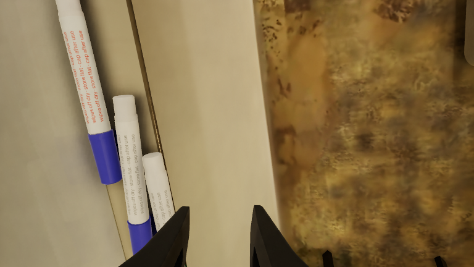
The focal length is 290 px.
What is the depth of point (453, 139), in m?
0.895
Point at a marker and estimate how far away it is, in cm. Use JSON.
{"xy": [86, 78], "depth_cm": 20.3}
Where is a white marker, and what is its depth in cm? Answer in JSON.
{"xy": [153, 178], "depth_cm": 20.9}
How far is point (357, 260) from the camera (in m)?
1.087
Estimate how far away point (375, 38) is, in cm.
87.9
